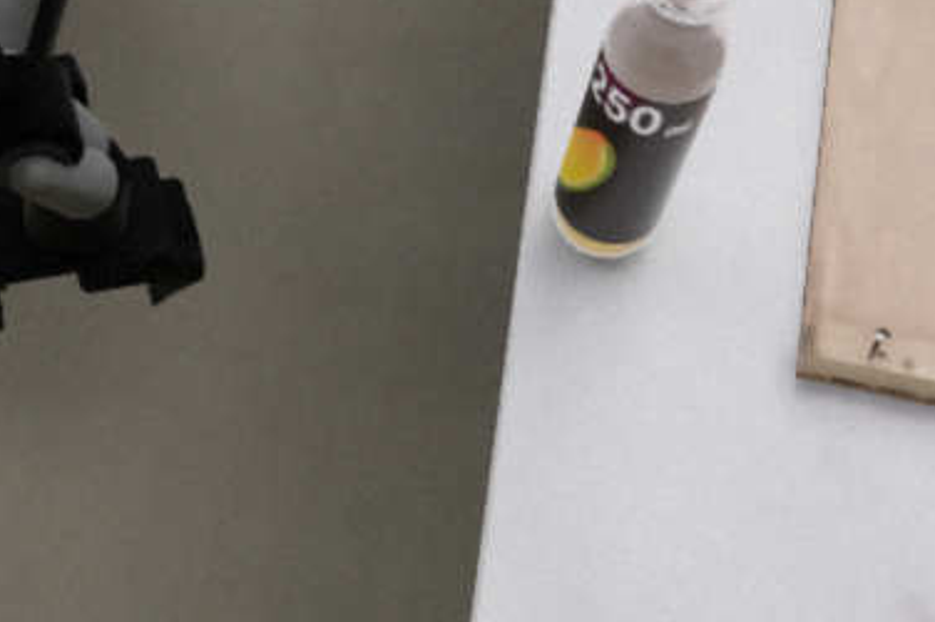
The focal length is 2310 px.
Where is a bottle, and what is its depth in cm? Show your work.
Location: (682, 70)
Edges: (579, 110), (690, 148)
Apparent size = √((690 − 579)² + (148 − 110)²) = 117 px
Physical size ≈ 4.9 cm
Depth = focal length × physical size / apparent size = 2310 × 4.9 / 117 = 96.7 cm
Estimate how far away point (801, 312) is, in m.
1.04
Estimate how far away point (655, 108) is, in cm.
93.7
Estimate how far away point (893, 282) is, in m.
1.05
